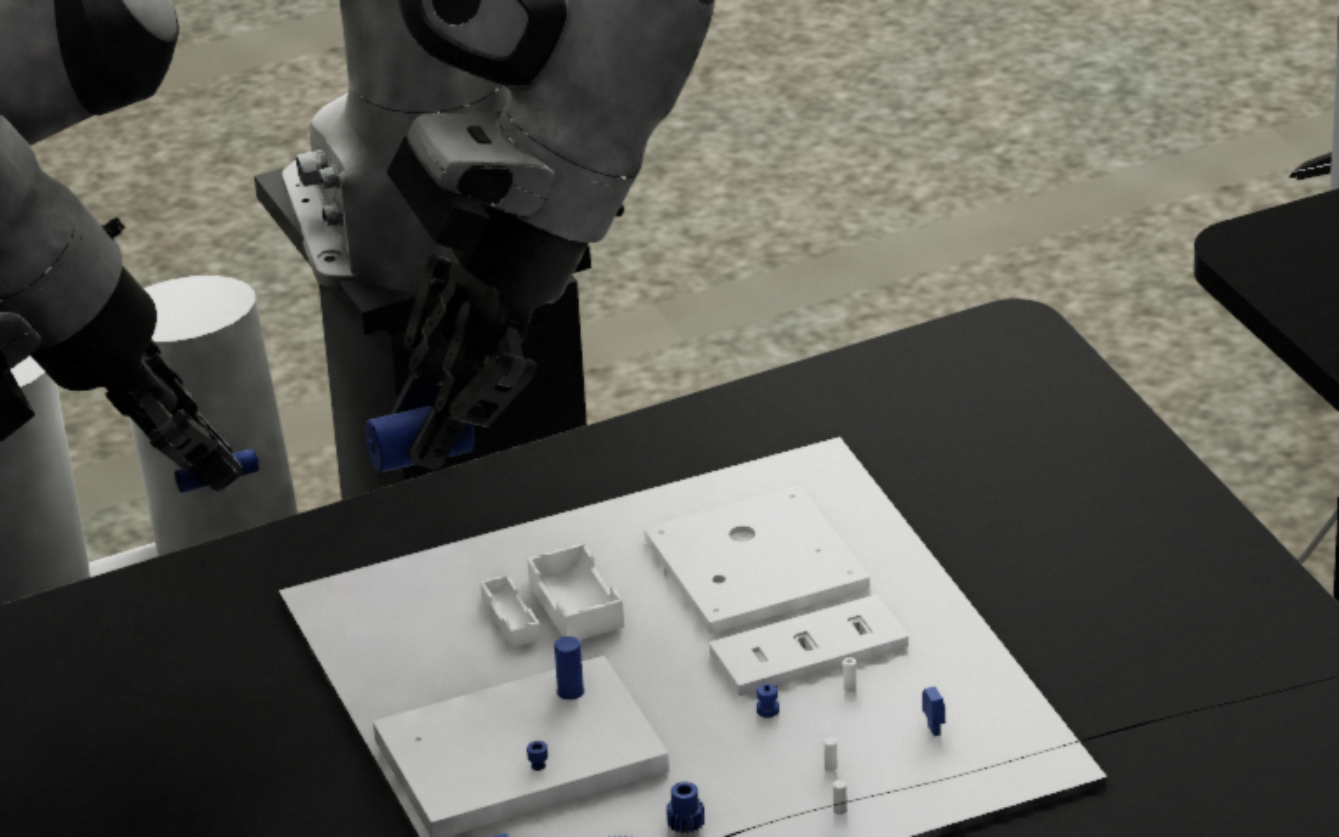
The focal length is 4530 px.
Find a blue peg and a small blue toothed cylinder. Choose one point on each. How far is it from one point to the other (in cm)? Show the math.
Blue peg: at (570, 686), depth ~ 270.4 cm
Small blue toothed cylinder: at (689, 818), depth ~ 262.0 cm
Offset across the image ~ 10.1 cm
Depth offset = 270.4 - 262.0 = 8.4 cm
Distance = sqrt(offset across the image**2 + depth offset**2) = sqrt(10.1**2 + 8.4**2) = 13.1 cm
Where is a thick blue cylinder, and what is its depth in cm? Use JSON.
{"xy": [384, 455], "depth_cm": 273.7}
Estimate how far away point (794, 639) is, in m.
2.76
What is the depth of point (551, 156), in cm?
264.9
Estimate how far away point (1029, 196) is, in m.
4.59
